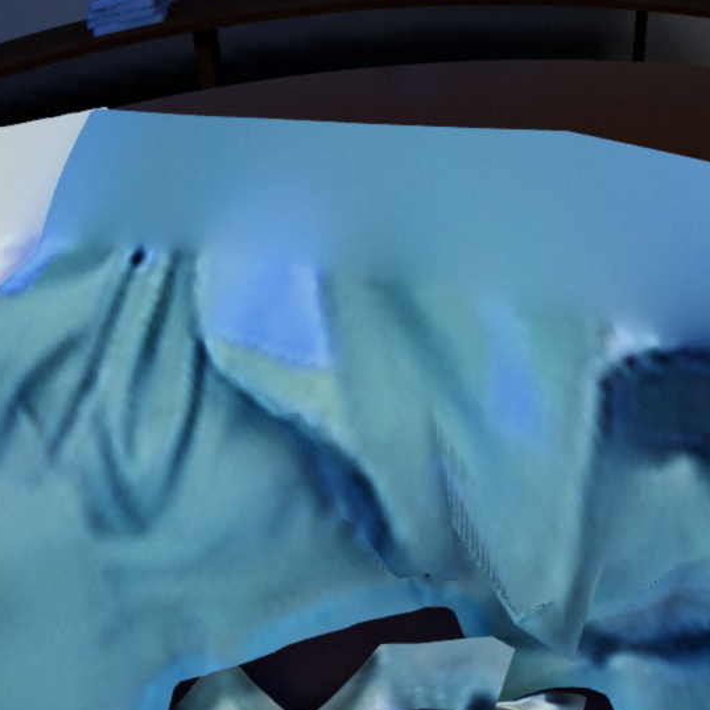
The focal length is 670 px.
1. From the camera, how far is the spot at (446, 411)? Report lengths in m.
The spot at (446, 411) sits about 0.207 metres away.
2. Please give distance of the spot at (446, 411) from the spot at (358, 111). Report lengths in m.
Roughly 0.794 metres in a straight line.
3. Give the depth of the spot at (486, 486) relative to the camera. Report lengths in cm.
About 16.5 centimetres.
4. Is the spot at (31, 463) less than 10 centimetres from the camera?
no
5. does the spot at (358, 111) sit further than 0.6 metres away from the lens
yes
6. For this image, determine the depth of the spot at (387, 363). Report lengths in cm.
23.0 centimetres.
